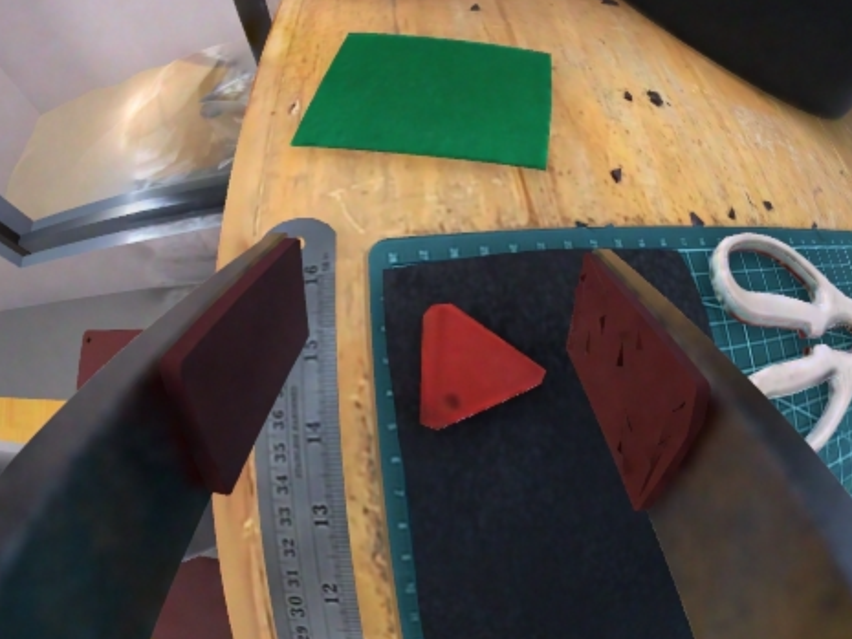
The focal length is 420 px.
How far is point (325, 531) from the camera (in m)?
0.110
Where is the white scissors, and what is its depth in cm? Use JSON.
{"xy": [807, 317], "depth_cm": 12.8}
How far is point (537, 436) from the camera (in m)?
0.118
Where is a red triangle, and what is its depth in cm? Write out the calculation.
Position in the image: (468, 385)
Endpoints: (427, 426), (493, 333)
Size in pixels = √((493 − 427)² + (426 − 333)²) = 114 px
True size ≈ 3.2 cm
Distance from the camera = focal length × true size / size in pixels = 420 × 3.2 / 114 = 11.8 cm
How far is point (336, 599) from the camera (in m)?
0.103
